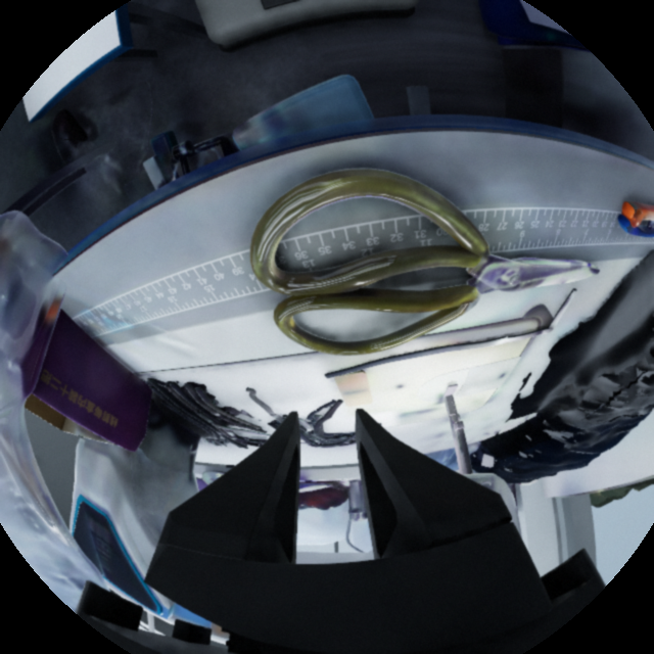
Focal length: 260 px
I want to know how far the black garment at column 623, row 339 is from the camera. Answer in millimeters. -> The black garment at column 623, row 339 appears at a camera distance of 153 mm.
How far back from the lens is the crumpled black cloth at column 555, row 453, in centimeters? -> The crumpled black cloth at column 555, row 453 sits 32.6 cm from the camera.
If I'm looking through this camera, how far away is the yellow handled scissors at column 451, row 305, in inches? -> The distance between the lens and the yellow handled scissors at column 451, row 305 is 4.5 in.
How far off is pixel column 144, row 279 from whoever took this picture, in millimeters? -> Measured from the camera, pixel column 144, row 279 is 111 mm away.
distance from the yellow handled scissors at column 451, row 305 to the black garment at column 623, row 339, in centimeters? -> The distance from the yellow handled scissors at column 451, row 305 to the black garment at column 623, row 339 is 26.9 cm.
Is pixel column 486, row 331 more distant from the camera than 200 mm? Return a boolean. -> False
